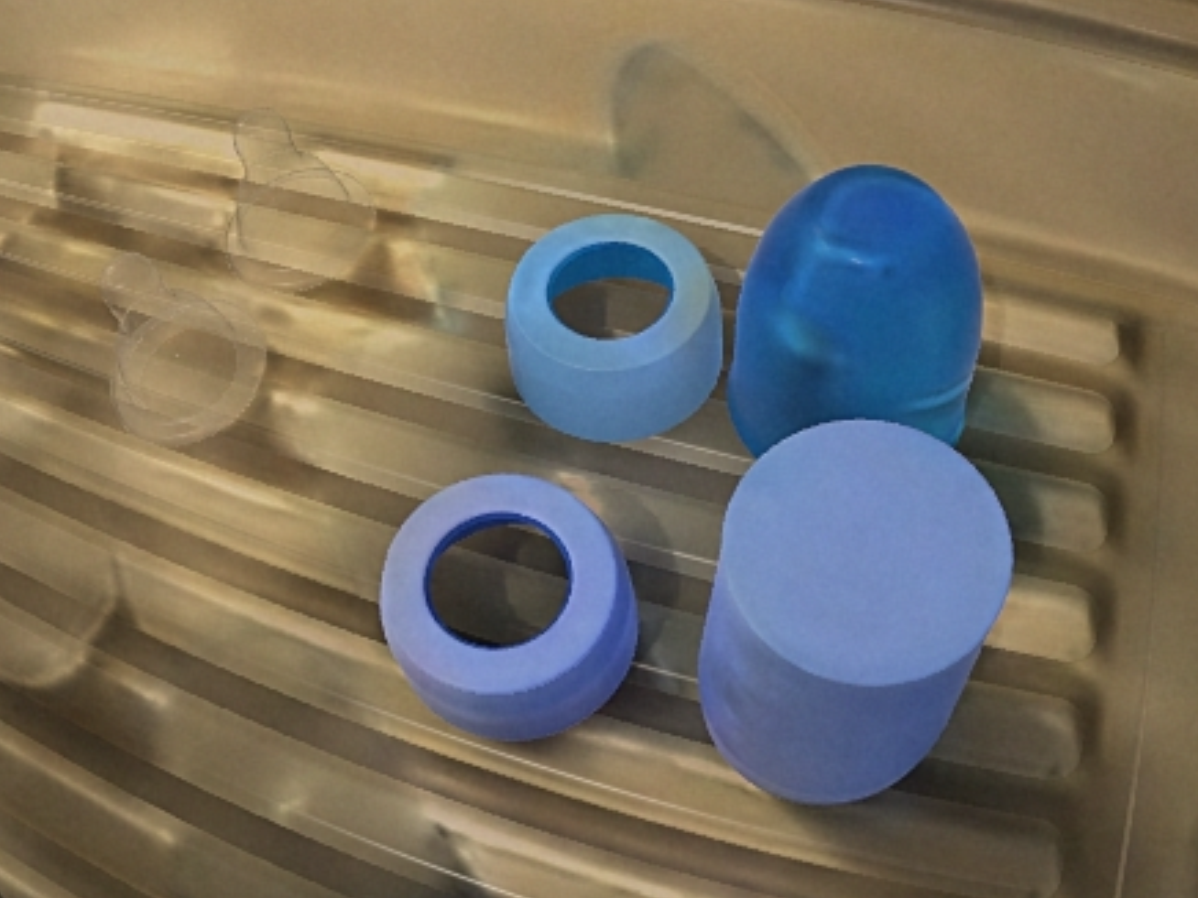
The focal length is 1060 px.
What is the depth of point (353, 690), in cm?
17.4
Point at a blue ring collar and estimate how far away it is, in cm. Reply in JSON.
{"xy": [548, 687], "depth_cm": 15.6}
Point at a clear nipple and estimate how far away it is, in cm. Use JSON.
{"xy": [300, 248], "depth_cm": 22.7}
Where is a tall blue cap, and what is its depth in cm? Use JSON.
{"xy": [853, 509], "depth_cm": 13.0}
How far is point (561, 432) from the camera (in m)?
0.210
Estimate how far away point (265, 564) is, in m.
0.191
